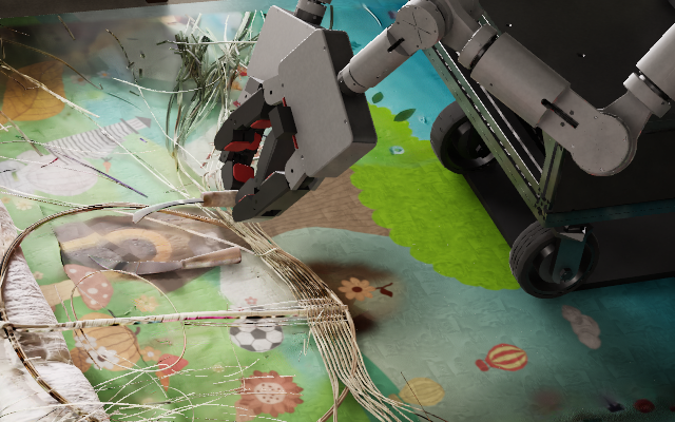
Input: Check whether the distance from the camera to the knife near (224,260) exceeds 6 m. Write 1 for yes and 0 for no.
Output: 0
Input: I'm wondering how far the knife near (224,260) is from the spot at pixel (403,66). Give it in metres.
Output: 0.69
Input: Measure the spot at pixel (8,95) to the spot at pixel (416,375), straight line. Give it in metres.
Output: 0.91
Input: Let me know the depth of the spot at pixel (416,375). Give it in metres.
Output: 2.89
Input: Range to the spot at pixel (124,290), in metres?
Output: 2.95
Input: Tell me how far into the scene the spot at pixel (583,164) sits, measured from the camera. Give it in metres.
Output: 2.47
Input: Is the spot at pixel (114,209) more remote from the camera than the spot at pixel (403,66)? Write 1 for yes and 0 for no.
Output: 0
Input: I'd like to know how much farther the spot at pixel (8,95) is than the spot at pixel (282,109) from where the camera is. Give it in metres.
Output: 0.66
